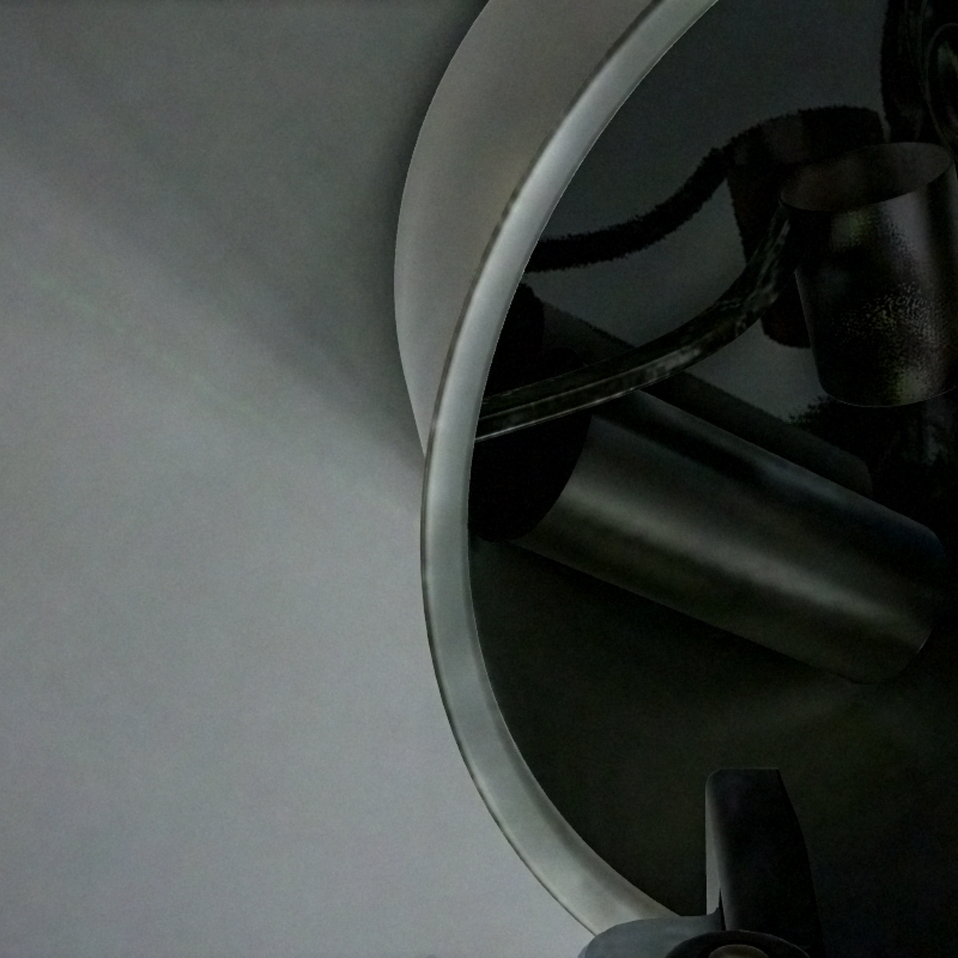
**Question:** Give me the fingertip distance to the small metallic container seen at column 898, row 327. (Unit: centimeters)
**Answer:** 13.3 cm

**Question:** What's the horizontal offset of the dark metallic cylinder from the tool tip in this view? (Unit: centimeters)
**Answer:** 1.4 cm to the left

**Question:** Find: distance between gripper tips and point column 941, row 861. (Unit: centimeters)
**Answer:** 11.5 cm

